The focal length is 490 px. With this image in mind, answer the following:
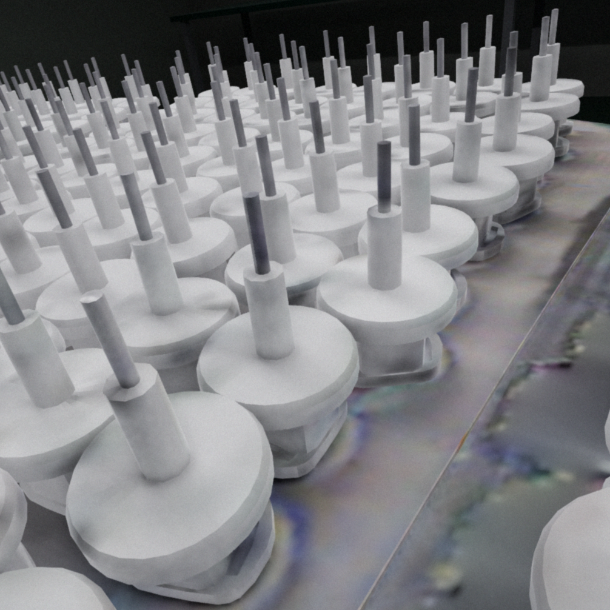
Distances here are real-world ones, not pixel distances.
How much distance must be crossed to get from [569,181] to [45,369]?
22.4 cm

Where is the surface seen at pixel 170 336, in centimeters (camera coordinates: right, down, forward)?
(-3.2, 0.7, 11.7)

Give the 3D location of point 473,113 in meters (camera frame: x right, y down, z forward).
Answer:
(0.054, -0.062, 0.159)

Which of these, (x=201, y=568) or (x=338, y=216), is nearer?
(x=201, y=568)

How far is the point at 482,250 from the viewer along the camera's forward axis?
174mm

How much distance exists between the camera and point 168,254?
0.396 ft

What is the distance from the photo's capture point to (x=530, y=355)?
13.8 cm

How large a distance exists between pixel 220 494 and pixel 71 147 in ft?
0.71

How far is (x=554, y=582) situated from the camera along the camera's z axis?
6.3 cm

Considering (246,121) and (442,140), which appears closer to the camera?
(442,140)

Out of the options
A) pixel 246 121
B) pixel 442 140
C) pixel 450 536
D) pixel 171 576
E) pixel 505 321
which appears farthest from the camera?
pixel 246 121

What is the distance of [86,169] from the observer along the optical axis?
245 millimetres

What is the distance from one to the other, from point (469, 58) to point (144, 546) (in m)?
0.27

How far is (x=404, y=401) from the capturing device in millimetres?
126

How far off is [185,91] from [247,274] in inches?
10.91

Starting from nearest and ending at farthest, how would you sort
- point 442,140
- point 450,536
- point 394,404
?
1. point 450,536
2. point 394,404
3. point 442,140

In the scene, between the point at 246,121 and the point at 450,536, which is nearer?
the point at 450,536

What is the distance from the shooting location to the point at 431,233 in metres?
0.15

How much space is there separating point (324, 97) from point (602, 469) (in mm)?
283

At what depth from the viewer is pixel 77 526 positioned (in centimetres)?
7.7

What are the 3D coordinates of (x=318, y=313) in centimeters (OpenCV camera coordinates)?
(0.3, 0.2, 11.8)

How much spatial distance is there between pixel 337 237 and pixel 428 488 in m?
0.08

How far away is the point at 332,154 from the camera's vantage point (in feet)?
0.52
